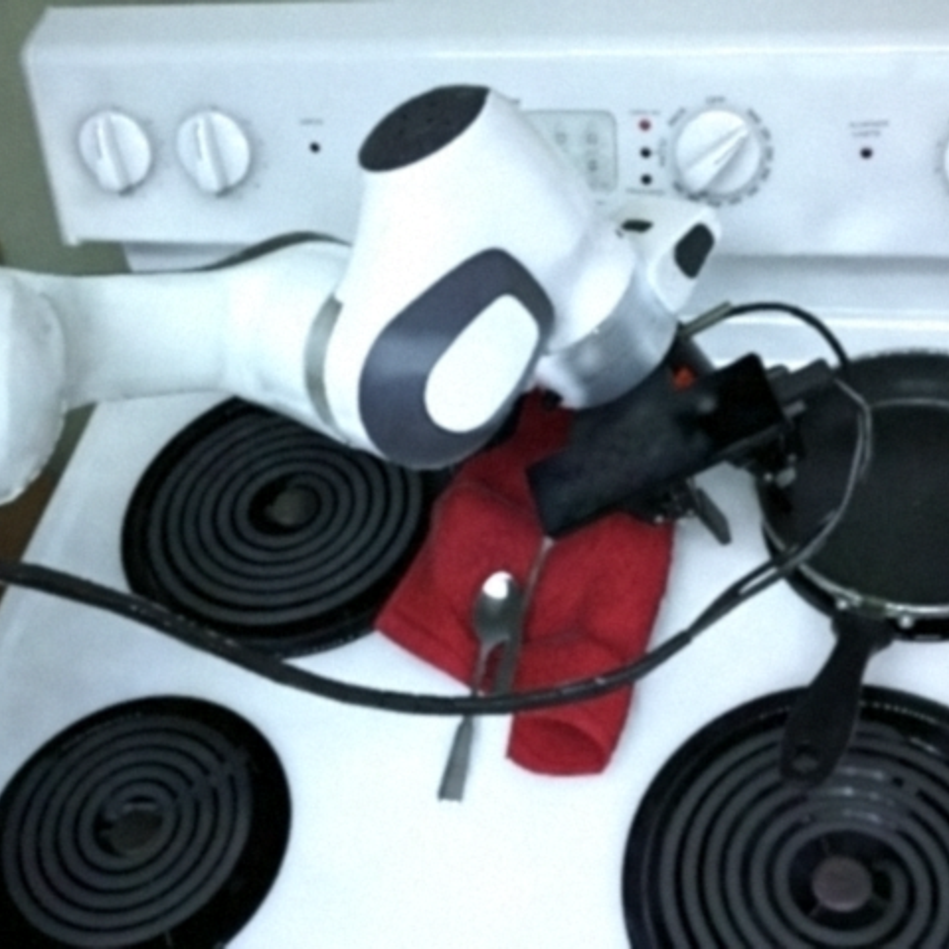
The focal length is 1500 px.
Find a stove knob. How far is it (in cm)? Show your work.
Pixel: (101, 147)
Opposite edges: (93, 115), (138, 179)
Apparent size = √((138 − 93)² + (179 − 115)²) = 78 px
Physical size ≈ 5.1 cm
Depth = focal length × physical size ÷ apparent size = 1500 × 5.1 ÷ 78 = 98.1 cm
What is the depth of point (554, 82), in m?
0.934
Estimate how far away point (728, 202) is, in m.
0.945
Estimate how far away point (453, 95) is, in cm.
70.6
